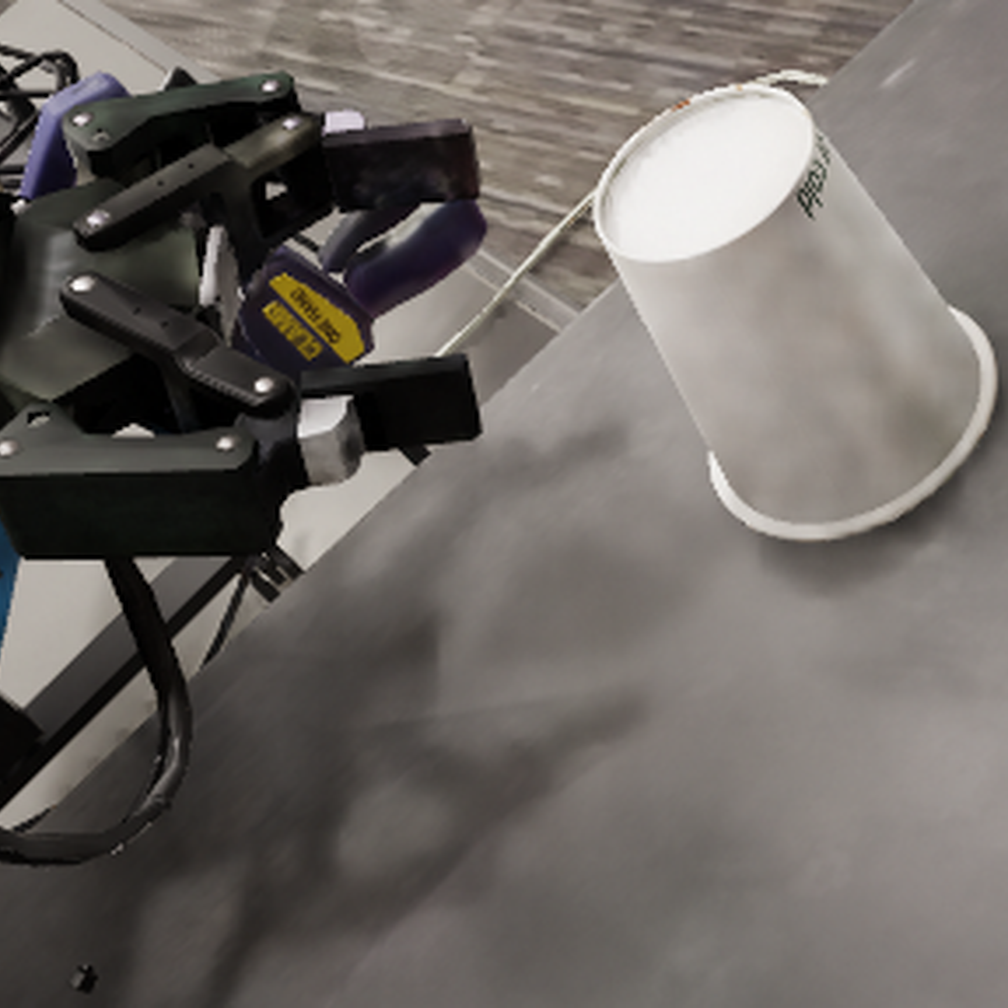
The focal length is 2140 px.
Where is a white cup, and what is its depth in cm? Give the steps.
Pixel: (806, 442)
Edges: (693, 98), (901, 514)
Size in the image = √((901 − 693)² + (514 − 98)²) = 465 px
Real size ≈ 11.3 cm
Distance from the camera = focal length × real size ÷ size in the image = 2140 × 11.3 ÷ 465 = 52.0 cm
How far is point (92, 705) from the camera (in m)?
1.874
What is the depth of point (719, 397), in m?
0.510
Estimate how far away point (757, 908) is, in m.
0.476
